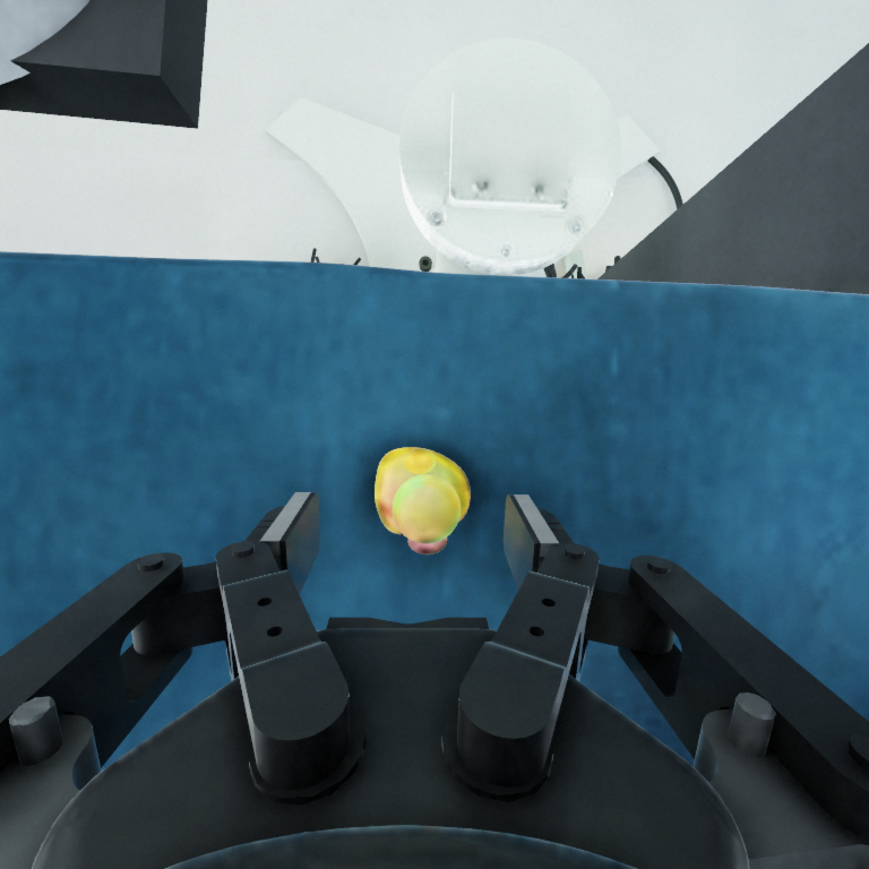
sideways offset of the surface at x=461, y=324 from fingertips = Right 20 millimetres
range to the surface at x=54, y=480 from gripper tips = 147 millimetres
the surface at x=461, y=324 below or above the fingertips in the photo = Above
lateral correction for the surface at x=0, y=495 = Left
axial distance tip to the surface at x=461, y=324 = 49 millimetres
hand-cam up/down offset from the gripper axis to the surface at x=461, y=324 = Up 65 millimetres
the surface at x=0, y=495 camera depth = 180 millimetres
